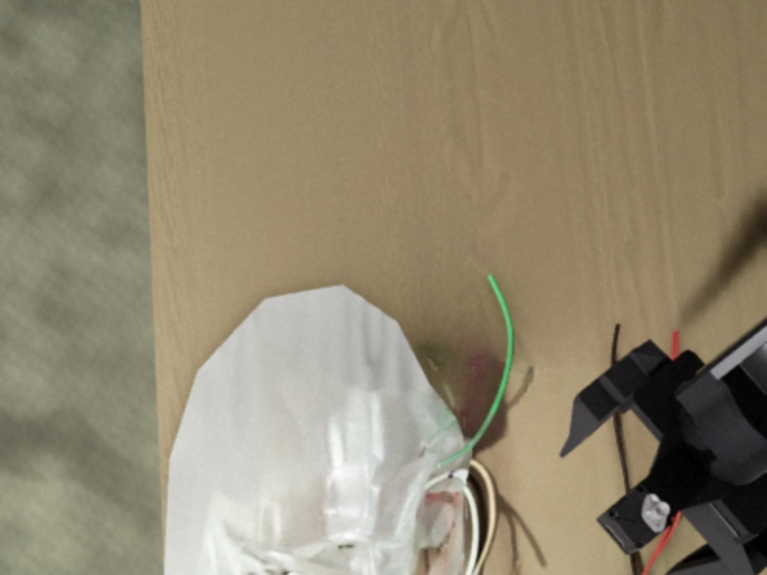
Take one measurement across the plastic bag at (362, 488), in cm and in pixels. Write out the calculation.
Actual size ≈ 22.4 cm
Edge pixels: (174, 445), (467, 513)
Size in the image = √((467 - 174)² + (513 - 445)²) = 301 px
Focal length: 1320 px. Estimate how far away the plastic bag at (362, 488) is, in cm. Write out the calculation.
Depth = focal length · actual size / size in the image = 1320 · 22.4 / 301 = 98.2 cm
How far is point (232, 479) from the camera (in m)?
0.96
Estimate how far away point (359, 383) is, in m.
0.95
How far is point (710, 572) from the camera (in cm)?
75.4
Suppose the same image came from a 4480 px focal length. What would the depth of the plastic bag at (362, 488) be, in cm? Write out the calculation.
Depth = focal length · actual size / size in the image = 4480 · 22.4 / 301 = 333.4 cm
